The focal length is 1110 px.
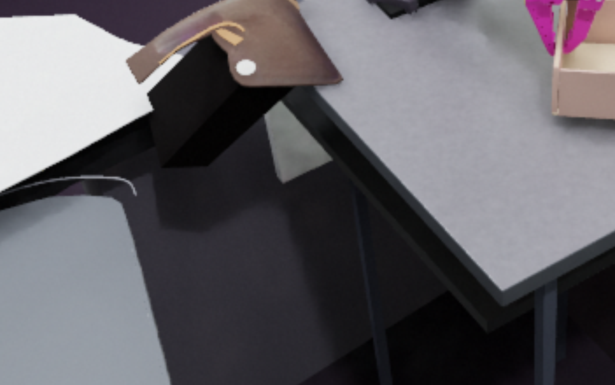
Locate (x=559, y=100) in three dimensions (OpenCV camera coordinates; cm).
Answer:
(20.6, -7.5, 89.7)

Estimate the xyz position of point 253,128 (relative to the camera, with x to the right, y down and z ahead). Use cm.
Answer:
(-6.5, -7.7, 134.4)

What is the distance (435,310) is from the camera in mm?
1753

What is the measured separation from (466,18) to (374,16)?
0.294ft

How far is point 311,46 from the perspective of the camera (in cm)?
102.3

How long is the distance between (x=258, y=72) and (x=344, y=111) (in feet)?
0.295

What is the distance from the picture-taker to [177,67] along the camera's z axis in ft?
3.640

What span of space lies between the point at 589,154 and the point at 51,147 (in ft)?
1.734

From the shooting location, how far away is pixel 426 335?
5.648 feet

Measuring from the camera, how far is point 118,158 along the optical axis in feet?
3.894

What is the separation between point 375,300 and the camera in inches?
53.26

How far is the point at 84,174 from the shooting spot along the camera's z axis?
1.176m

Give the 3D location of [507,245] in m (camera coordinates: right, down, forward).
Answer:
(0.151, 0.040, 0.837)

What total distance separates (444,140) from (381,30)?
17.0cm

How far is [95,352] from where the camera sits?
3.198ft

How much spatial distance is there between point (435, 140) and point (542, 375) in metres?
0.228

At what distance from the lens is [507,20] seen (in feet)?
3.403
